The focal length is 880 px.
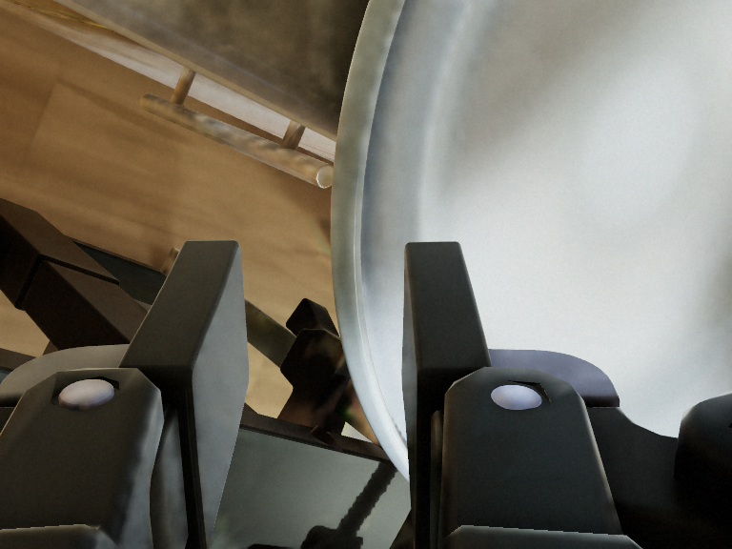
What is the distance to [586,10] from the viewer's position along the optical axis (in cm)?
21.3

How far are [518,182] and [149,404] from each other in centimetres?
16.1

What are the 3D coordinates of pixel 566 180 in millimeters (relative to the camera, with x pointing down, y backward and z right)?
(-24, -228, 52)

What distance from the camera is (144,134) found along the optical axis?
3.686 ft

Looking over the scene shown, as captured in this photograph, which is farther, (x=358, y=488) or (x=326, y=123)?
(x=358, y=488)

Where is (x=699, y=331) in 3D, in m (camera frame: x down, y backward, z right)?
(0.018, -0.285, 0.108)

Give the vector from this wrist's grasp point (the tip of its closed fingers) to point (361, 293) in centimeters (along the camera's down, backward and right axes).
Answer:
(-0.2, -5.4, 0.5)

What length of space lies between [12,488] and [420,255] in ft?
0.194

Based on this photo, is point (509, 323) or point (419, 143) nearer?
point (419, 143)

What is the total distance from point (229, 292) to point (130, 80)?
1.054 meters

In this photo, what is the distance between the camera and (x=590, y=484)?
0.060 metres

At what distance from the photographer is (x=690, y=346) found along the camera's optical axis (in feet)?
0.930

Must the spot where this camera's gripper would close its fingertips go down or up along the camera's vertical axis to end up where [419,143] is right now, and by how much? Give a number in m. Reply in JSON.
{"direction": "up", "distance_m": 0.032}

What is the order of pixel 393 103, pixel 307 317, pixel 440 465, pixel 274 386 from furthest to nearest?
1. pixel 274 386
2. pixel 307 317
3. pixel 393 103
4. pixel 440 465

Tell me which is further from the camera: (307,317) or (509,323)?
(307,317)

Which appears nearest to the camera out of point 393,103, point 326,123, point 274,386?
point 393,103

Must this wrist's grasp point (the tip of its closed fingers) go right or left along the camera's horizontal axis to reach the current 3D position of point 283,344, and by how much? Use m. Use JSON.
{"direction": "left", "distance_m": 0.032}

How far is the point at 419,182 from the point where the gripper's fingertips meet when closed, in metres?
0.072

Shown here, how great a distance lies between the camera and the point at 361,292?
17.2 centimetres

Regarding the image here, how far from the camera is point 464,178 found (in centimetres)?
20.7

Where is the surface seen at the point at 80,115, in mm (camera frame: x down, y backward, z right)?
(-193, -1068, -348)

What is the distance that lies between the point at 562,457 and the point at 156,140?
3.692 feet

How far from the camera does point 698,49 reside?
9.59 inches

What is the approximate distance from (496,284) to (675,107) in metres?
0.076

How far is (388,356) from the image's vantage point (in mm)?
188

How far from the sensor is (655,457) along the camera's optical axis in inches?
2.84
